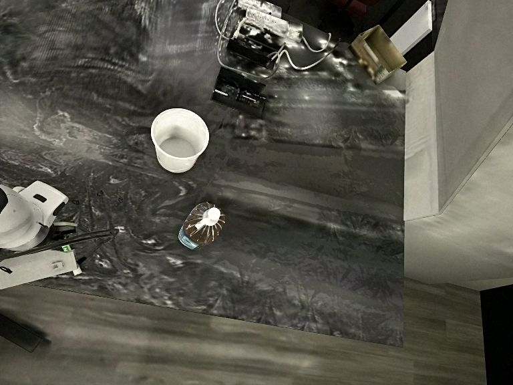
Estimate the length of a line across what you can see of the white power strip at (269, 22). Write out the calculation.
True size ≈ 25.5 cm
Edge pixels: (245, 14), (302, 33)
Size in pixels = √((302 - 245)² + (33 - 14)²) = 60 px
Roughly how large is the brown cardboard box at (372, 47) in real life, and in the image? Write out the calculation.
True size ≈ 24.0 cm
Edge pixels: (361, 33), (392, 74)
Size in pixels = √((392 - 361)² + (74 - 33)²) = 51 px
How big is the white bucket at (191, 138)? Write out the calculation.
True size ≈ 19.4 cm
Edge pixels: (172, 108), (189, 169)
Size in pixels = √((189 - 172)² + (169 - 108)²) = 63 px
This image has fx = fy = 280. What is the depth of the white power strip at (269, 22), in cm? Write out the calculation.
Distance from the camera = focal length × true size / size in pixels = 280 × 25.5 / 60 = 119.0 cm
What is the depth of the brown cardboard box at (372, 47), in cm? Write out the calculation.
Distance from the camera = focal length × true size / size in pixels = 280 × 24.0 / 51 = 131.8 cm
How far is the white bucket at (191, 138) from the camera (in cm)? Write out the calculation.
Distance from the camera = focal length × true size / size in pixels = 280 × 19.4 / 63 = 86.2 cm
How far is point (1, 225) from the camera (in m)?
0.39
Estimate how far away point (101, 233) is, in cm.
80.1
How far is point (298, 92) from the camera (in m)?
1.18
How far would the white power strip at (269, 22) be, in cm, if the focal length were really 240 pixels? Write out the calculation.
Distance from the camera = focal length × true size / size in pixels = 240 × 25.5 / 60 = 102.0 cm
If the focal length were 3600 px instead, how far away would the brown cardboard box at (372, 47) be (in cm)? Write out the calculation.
Distance from the camera = focal length × true size / size in pixels = 3600 × 24.0 / 51 = 1694.1 cm
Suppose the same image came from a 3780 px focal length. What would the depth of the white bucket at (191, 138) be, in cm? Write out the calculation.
Distance from the camera = focal length × true size / size in pixels = 3780 × 19.4 / 63 = 1164.0 cm
